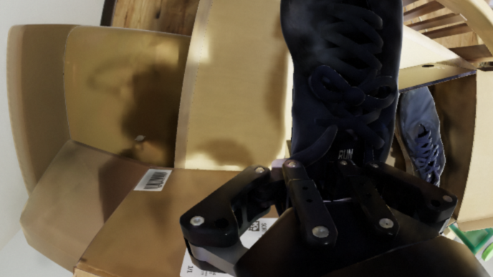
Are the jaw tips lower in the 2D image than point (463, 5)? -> yes
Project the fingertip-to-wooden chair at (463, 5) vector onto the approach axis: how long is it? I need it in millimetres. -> 142 millimetres
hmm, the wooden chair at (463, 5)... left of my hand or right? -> right
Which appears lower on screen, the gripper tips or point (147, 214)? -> point (147, 214)
